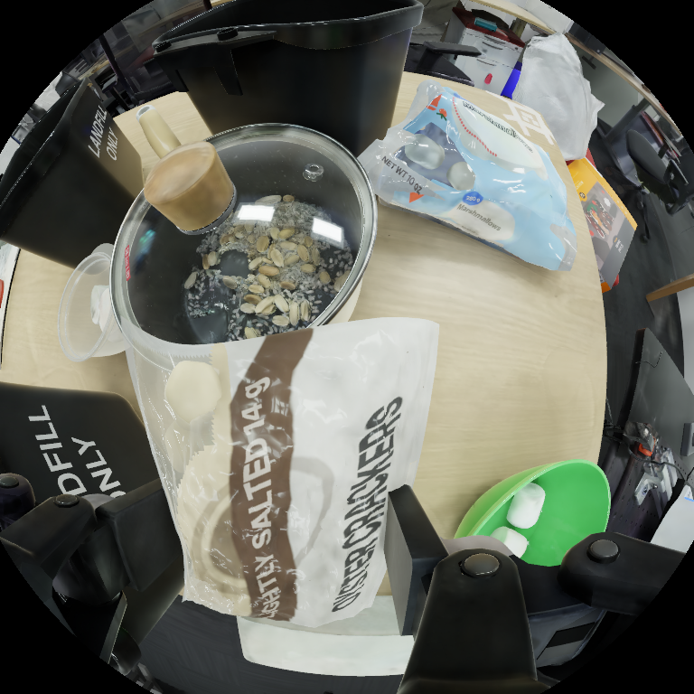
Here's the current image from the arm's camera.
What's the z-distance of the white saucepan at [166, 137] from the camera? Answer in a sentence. Measured from the camera, the white saucepan at [166, 137] is 14.8 centimeters away.
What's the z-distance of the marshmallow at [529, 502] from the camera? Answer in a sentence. Measured from the camera, the marshmallow at [529, 502] is 16.4 centimeters away.
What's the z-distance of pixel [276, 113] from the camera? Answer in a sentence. Measured from the camera, pixel [276, 113] is 13.4 centimeters away.
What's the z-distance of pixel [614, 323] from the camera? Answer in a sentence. Measured from the camera, pixel [614, 323] is 96.3 centimeters away.
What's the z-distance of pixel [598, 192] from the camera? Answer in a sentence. Measured from the camera, pixel [598, 192] is 39.7 centimeters away.
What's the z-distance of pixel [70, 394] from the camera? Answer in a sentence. Measured from the camera, pixel [70, 394] is 12.4 centimeters away.
